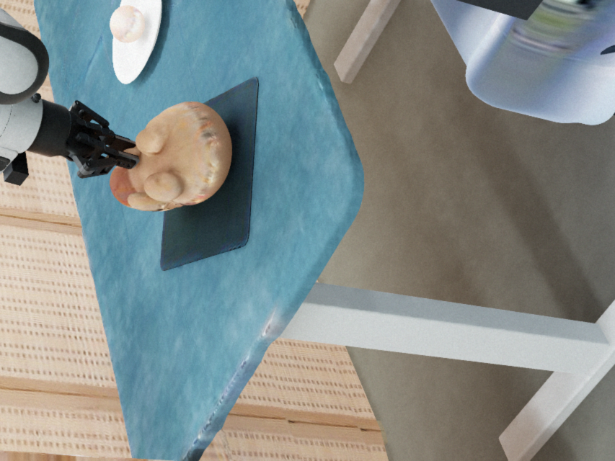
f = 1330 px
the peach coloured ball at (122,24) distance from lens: 7 feet
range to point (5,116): 6 feet
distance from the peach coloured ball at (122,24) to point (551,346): 3 feet
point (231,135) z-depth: 6 feet
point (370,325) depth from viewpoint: 7 feet
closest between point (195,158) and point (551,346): point (195,158)
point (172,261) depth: 7 feet
